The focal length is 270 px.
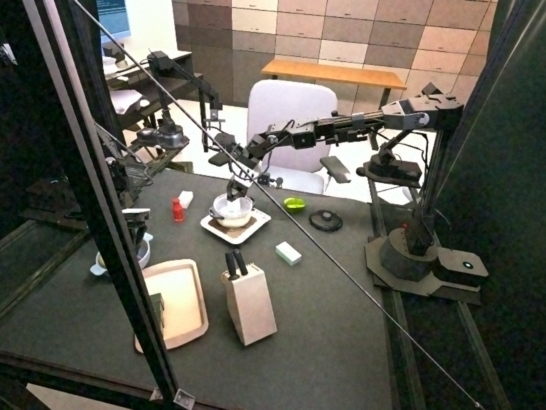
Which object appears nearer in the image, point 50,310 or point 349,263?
point 50,310

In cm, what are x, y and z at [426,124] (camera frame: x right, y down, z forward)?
(28.5, -14.9, 50.9)

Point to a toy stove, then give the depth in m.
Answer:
(230,235), 0.787 m

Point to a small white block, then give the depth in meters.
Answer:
(288, 253), 0.771 meters

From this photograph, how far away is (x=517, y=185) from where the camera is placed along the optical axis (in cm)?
65.6

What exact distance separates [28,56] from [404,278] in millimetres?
788

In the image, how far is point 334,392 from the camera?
0.520 m

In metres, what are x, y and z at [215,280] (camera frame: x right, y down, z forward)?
(-0.148, 0.194, 0.703)

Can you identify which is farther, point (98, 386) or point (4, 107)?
point (4, 107)

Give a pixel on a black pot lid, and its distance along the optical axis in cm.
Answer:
[321,219], 90.9 cm

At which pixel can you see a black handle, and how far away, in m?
(229, 264), 0.545 m

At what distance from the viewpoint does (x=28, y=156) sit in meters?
0.829

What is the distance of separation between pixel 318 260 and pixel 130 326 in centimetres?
48.8

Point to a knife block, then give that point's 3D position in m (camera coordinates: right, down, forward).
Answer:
(254, 286), at (-0.038, 0.165, 0.557)

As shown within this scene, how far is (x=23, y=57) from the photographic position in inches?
6.02

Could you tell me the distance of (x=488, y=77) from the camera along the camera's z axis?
735mm

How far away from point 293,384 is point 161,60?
110.7 cm

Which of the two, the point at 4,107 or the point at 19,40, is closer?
the point at 19,40

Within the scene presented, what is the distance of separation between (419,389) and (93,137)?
0.650 metres

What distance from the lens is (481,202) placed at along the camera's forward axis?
2.389 ft

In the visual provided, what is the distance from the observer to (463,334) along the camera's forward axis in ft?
2.079

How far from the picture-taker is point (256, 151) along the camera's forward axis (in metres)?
0.643
